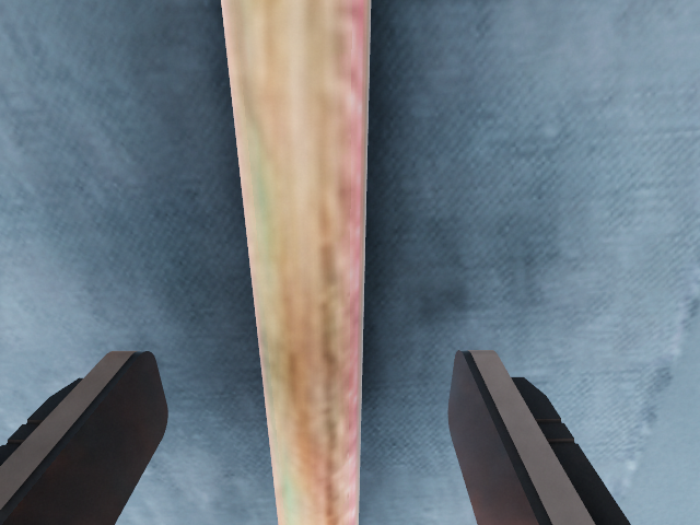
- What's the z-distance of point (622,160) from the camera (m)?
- Approximately 0.093m.
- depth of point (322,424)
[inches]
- Approximately 3.7in.
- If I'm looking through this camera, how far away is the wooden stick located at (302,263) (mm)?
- Approximately 75mm.
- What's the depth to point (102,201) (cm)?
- Approximately 9.7cm.
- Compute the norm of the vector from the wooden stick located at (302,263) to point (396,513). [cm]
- Approximately 12.2cm.
